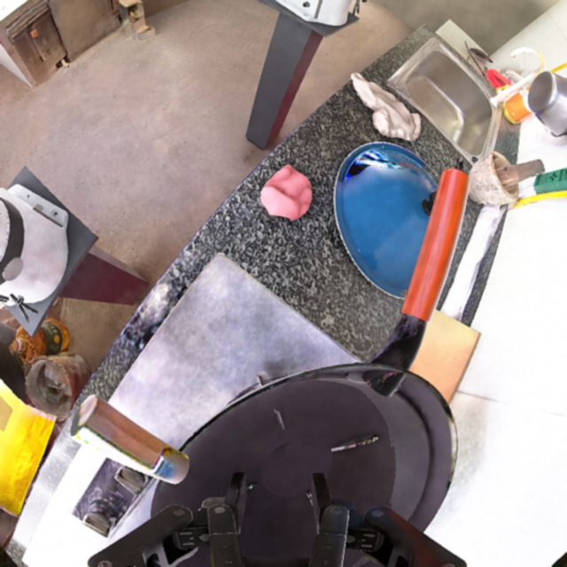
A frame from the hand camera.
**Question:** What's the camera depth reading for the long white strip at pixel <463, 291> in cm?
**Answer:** The image puts the long white strip at pixel <463, 291> at a depth of 52.1 cm.

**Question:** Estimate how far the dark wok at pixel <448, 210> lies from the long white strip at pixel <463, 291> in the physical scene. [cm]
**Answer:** The 3D distance between the long white strip at pixel <463, 291> and the dark wok at pixel <448, 210> comes to 38.2 cm.

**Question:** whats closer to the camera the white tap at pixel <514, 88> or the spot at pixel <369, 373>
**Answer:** Of the white tap at pixel <514, 88> and the spot at pixel <369, 373>, the one in front from the camera's view is the spot at pixel <369, 373>.

